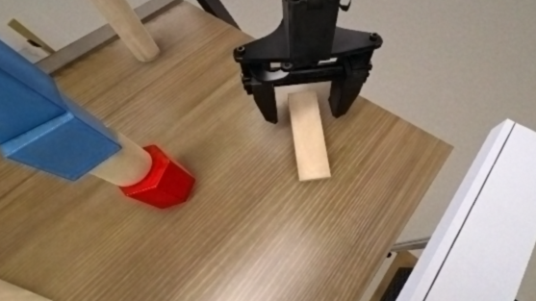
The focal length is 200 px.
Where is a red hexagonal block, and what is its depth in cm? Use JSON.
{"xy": [165, 187], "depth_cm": 15.1}
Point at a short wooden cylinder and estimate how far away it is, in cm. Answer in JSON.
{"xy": [123, 173], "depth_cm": 13.0}
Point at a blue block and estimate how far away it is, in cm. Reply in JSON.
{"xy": [49, 148], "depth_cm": 9.4}
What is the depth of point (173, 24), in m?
0.28
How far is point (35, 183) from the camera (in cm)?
19.0
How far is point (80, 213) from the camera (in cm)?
17.7
